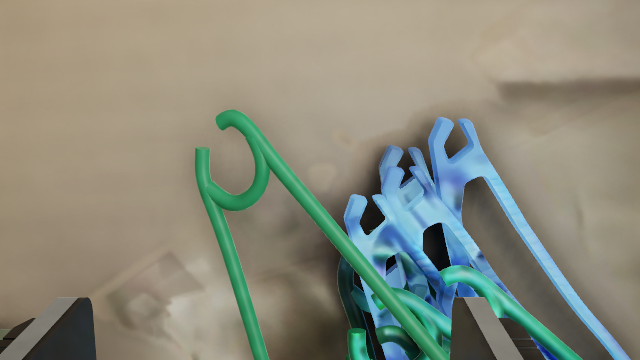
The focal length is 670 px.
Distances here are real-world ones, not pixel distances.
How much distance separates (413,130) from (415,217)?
4.5 cm

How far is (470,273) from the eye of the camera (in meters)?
0.314

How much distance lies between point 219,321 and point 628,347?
0.221 m

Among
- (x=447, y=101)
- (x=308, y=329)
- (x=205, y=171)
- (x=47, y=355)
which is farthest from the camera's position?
(x=308, y=329)

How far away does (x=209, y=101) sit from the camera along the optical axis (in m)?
0.338

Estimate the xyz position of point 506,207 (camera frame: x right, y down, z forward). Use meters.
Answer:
(0.091, 0.013, 0.329)

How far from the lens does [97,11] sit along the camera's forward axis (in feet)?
1.084

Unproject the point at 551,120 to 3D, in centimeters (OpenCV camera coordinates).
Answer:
(11.6, -3.0, 33.8)

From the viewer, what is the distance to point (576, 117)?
0.338 meters

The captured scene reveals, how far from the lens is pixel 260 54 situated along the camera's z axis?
0.332 meters

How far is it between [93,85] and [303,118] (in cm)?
10.7

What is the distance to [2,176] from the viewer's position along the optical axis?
352mm

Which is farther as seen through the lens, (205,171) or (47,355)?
(205,171)

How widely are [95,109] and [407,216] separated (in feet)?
0.542

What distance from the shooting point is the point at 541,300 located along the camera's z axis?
360 mm

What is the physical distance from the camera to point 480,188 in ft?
1.135

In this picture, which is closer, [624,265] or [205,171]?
[205,171]
